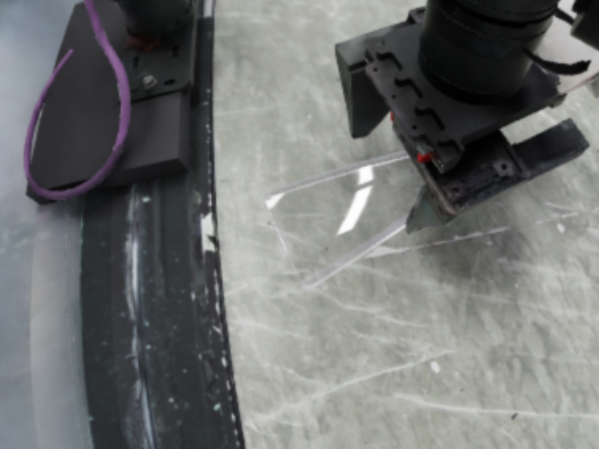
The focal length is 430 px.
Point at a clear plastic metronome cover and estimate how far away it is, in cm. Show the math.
Pixel: (375, 199)
Opposite edges: (331, 169), (371, 249)
Apparent size = sqrt((371 - 331)**2 + (249 - 169)**2) = 89 px
Physical size ~ 6.4 cm
Depth = focal length * physical size / apparent size = 430 * 6.4 / 89 = 30.9 cm
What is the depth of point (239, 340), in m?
0.274
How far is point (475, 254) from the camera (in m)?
0.297
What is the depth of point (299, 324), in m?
0.279
